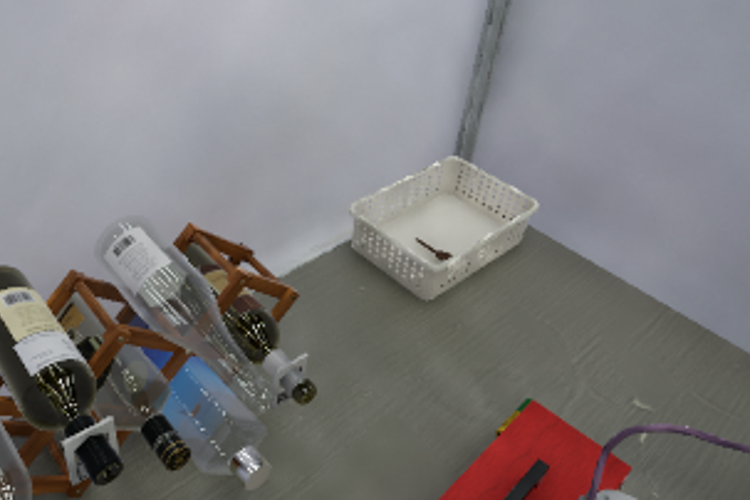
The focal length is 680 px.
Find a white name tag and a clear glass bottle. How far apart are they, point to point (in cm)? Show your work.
White name tag: at (80, 474), depth ≈ 63.9 cm
Clear glass bottle: at (129, 238), depth ≈ 79.6 cm
Gap across the image ≈ 21.6 cm
Depth gap = 79.6 − 63.9 = 15.7 cm
Total distance = √(gap across the image² + depth gap²) = √(21.6² + 15.7²) = 26.7 cm
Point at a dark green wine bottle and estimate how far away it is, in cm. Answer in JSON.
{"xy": [30, 367], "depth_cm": 65.5}
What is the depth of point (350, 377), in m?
0.99
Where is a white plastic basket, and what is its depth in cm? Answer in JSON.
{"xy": [464, 216], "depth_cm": 132.1}
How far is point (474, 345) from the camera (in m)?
1.06
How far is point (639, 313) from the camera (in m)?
1.14
